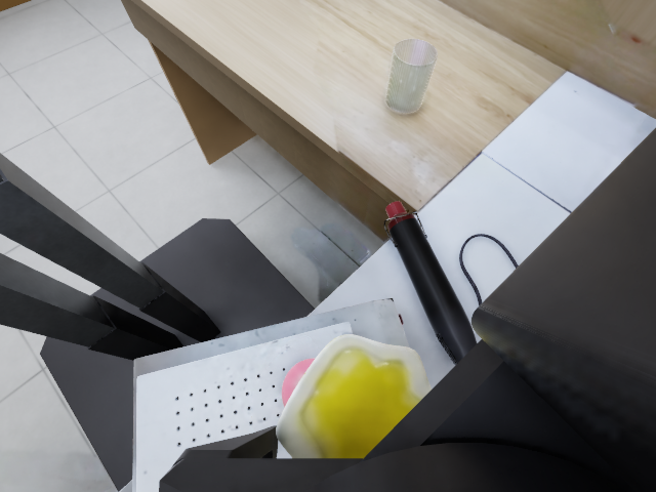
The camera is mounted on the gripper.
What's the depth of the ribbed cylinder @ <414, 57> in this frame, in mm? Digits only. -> 550
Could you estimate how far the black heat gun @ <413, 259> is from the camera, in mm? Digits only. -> 413
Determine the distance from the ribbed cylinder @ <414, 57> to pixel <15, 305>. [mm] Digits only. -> 667
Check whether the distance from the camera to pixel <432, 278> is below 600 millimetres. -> yes
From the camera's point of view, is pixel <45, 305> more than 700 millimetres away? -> no
